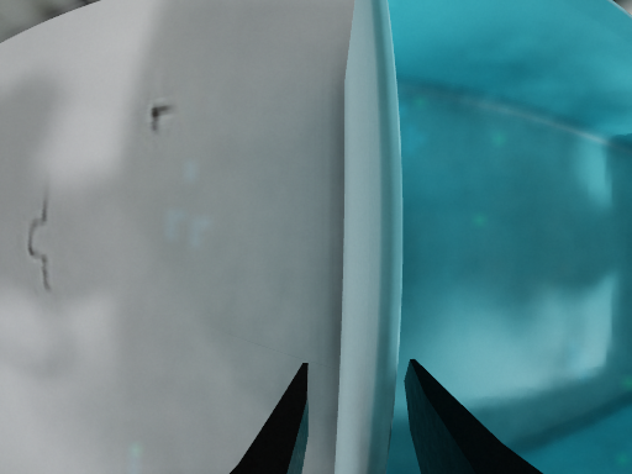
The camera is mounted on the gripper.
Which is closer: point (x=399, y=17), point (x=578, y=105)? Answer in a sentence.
When point (x=399, y=17) and point (x=578, y=105) are compared by distance to the camera, the closer is point (x=399, y=17).
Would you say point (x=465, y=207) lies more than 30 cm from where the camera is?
no
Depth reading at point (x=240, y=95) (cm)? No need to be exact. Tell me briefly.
From the lens, point (x=240, y=95) is about 16 cm away.
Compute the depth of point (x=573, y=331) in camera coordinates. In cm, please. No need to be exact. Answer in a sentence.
From where the picture was taken, point (x=573, y=331) is about 16 cm away.
